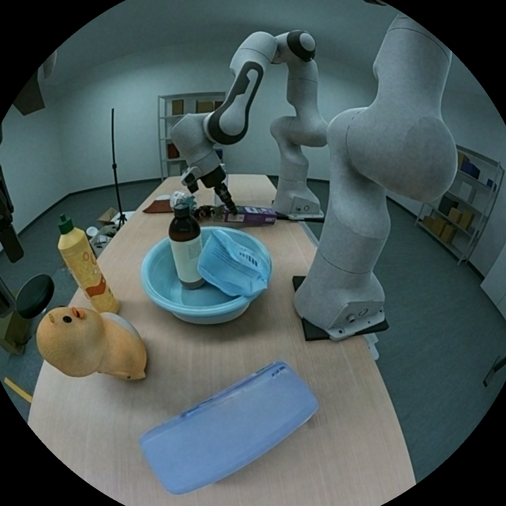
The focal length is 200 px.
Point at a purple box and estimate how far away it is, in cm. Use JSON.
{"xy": [243, 215], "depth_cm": 64.2}
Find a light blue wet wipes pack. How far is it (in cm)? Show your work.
Location: (228, 268)
Opposite edges: (203, 248), (263, 288)
Span in pixels = sqrt((263 - 203)**2 + (288 - 248)**2) = 72 px
True span ~ 10.4 cm
Depth = focal length * true span / span in pixels = 200 * 10.4 / 72 = 28.9 cm
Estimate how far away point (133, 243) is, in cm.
56.0
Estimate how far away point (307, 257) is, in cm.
55.7
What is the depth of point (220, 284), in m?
0.312
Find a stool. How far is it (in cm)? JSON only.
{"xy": [37, 294], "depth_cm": 57.7}
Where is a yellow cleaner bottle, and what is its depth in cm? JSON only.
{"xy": [76, 244], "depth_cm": 23.0}
